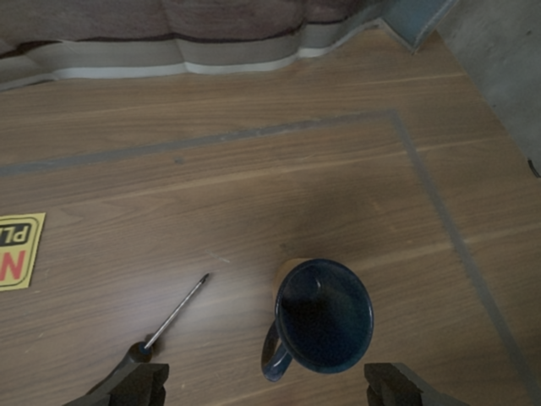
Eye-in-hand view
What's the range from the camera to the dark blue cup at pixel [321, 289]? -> I'd say 22.4 centimeters.
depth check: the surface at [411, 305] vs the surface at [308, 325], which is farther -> The surface at [411, 305], I'd say.
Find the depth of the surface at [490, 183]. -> It's about 29.7 centimeters away.
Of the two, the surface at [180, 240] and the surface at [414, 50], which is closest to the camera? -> That would be the surface at [180, 240].
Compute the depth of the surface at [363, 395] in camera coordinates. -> 20.1 centimeters from the camera.
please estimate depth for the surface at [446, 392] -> About 20.7 centimeters.
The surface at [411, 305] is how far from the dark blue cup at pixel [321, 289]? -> Around 13.4 centimeters.
